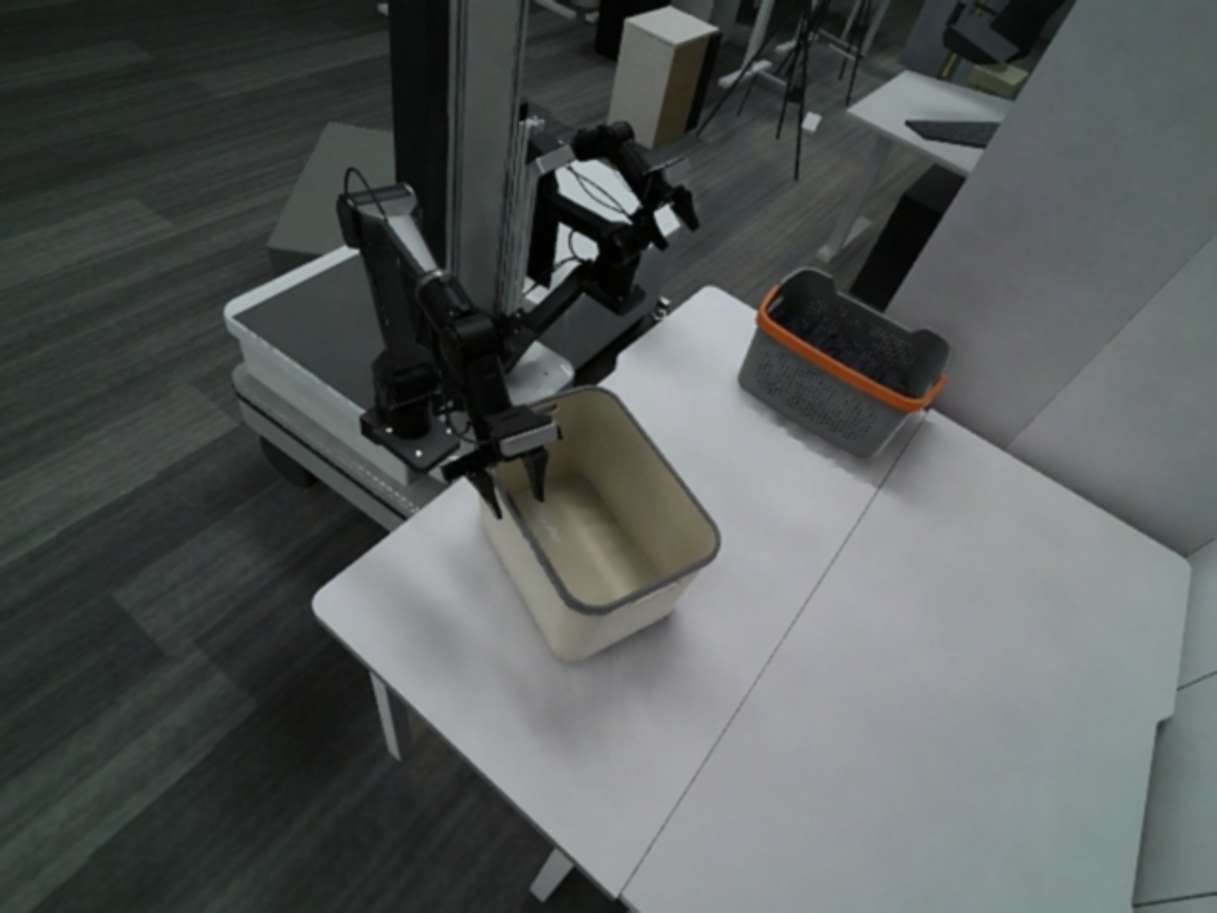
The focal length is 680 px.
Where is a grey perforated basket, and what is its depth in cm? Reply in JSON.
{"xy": [932, 345], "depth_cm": 140.5}
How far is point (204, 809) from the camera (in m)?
1.45
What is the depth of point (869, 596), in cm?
118.9
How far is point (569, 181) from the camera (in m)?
2.35
